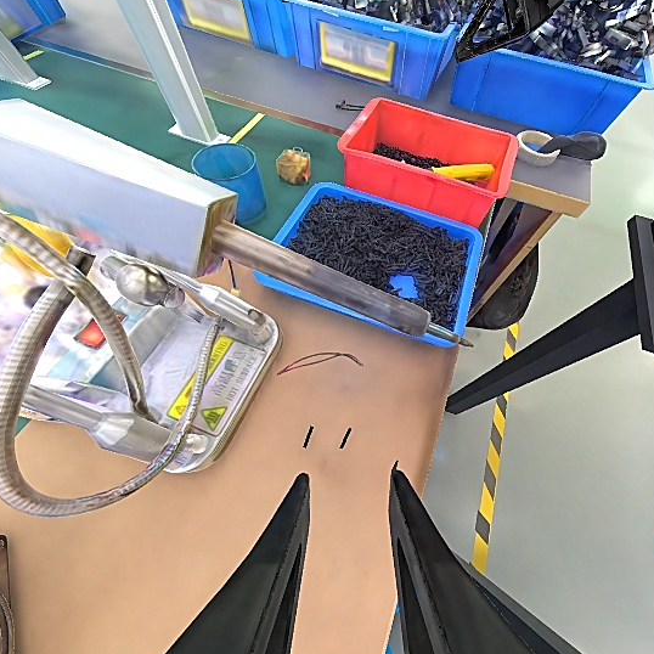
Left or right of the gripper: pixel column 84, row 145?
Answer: Left.
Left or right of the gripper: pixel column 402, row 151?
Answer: Right.
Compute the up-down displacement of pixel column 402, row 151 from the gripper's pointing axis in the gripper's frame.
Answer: 7.0 inches up.
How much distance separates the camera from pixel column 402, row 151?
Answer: 14.7 inches.
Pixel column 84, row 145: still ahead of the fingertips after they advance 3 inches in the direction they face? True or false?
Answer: False.
